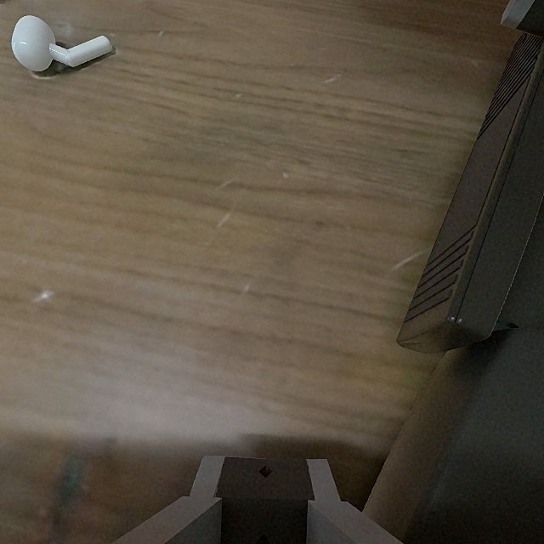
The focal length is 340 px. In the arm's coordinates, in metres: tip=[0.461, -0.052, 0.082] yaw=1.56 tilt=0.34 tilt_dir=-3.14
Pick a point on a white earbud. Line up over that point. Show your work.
White earbud: pixel (33, 43)
Where the gripper would land: (264, 469)
Gap right in the image: about -0.100 m
Gap up in the image: about 0.150 m
Image right, in the arm's axes = (cos(yaw), sin(yaw)) = (cos(1.56), sin(1.56)) = (0.011, 1.000)
Image up, in the arm's axes = (-sin(yaw), cos(yaw)) = (-1.000, 0.011)
Move = gap right * image right + gap up * image up = -0.100 * (0.011, 1.000) + 0.150 * (-1.000, 0.011) = (-0.151, -0.098) m
Target = tip + move = (0.461, -0.052) + (-0.151, -0.098) = (0.310, -0.150) m
Length of the move = sqrt((-0.151)^2 + (-0.098)^2) = 0.180 m
Already lined up (within 0.02 m)? 0.180 >= 0.02, so no
